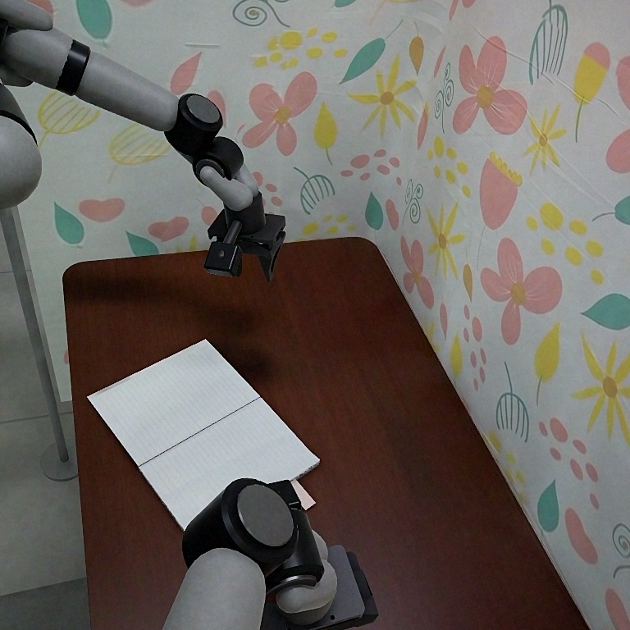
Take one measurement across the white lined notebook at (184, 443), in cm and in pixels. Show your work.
Physical size ≈ 21.2 cm
Edge pixels: (142, 474), (256, 392)
Size in pixels = √((256 − 142)² + (474 − 392)²) = 140 px
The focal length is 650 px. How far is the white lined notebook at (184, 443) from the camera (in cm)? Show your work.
Depth = focal length × physical size / size in pixels = 650 × 21.2 / 140 = 98.4 cm
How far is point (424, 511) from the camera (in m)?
0.925
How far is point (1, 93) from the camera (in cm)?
57.4
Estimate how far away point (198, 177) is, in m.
0.896
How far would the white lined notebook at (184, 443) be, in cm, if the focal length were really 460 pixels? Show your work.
Depth = focal length × physical size / size in pixels = 460 × 21.2 / 140 = 69.7 cm
